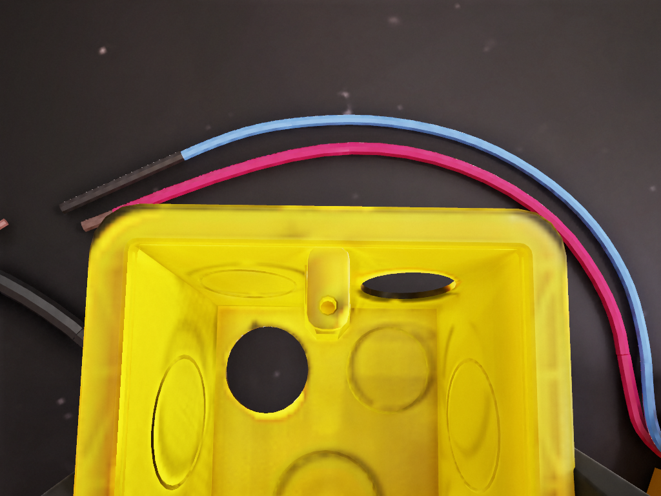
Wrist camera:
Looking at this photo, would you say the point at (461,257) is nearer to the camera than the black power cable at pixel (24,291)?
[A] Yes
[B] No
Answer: [A]
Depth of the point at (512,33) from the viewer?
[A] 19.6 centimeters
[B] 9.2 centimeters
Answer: [A]
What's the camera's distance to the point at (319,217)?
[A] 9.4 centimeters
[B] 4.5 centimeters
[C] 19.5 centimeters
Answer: [A]
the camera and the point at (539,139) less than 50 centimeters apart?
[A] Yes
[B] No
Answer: [A]
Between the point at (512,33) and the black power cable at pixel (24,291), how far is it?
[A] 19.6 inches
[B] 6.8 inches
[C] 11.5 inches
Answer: [B]
